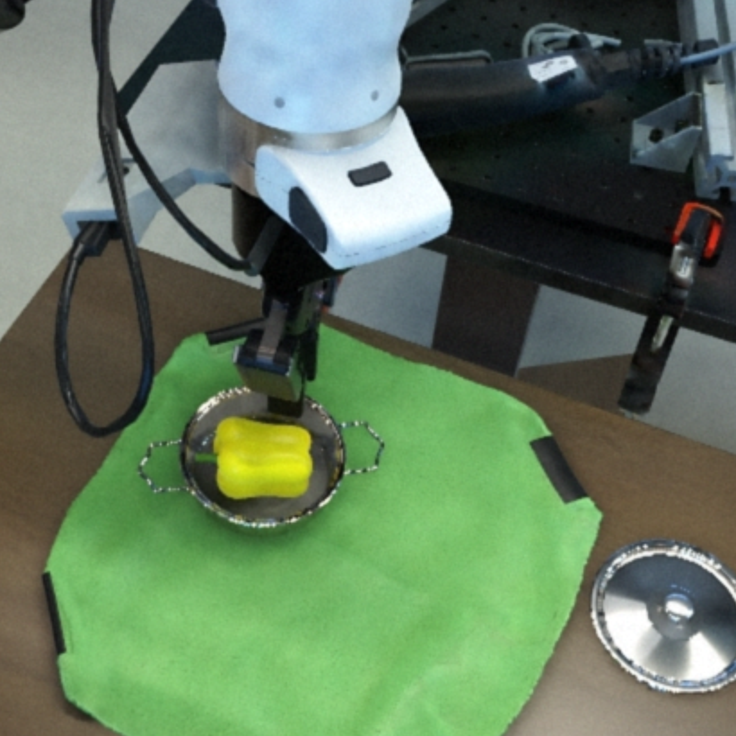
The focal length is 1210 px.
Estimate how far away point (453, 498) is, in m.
0.74
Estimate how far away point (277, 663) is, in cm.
66.4
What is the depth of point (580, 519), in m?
0.73
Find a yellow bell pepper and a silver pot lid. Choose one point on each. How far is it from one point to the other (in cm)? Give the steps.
Yellow bell pepper: at (268, 471), depth ≈ 69.6 cm
Silver pot lid: at (697, 627), depth ≈ 69.2 cm
Offset in the image plane ≈ 26.2 cm
Depth offset = 69.6 - 69.2 = 0.4 cm
Straight-line distance = sqrt(offset in the image plane^2 + depth offset^2) = sqrt(26.2^2 + 0.4^2) = 26.2 cm
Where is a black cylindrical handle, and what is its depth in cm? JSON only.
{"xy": [435, 90], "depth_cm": 81.6}
